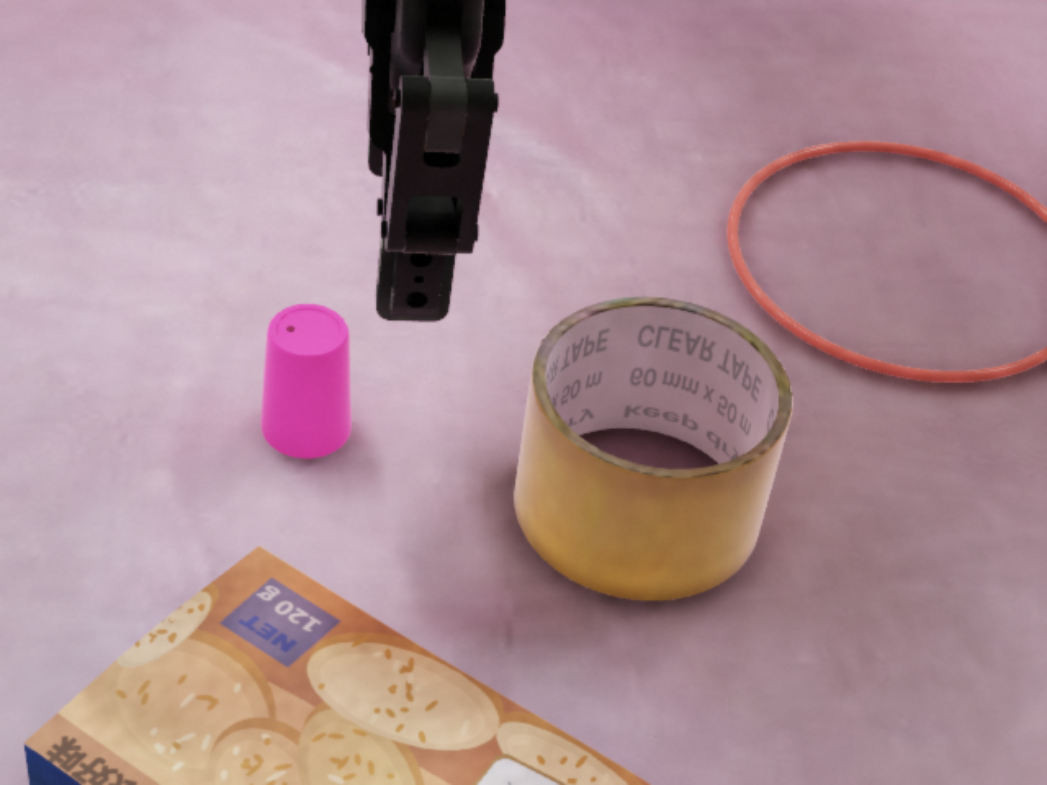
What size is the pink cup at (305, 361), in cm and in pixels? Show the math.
Actual span ≈ 5.4 cm
Edges: (305, 304), (305, 457)
Span in the image = 457 − 304 = 153 px
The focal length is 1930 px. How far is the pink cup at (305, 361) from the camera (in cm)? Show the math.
Distance = focal length × actual span ÷ span in the image = 1930 × 5.4 ÷ 153 = 68.1 cm
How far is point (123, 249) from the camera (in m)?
0.735
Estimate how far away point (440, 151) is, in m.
0.511
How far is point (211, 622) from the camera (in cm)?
55.2
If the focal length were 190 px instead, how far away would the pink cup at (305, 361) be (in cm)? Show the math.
Distance = focal length × actual span ÷ span in the image = 190 × 5.4 ÷ 153 = 6.7 cm
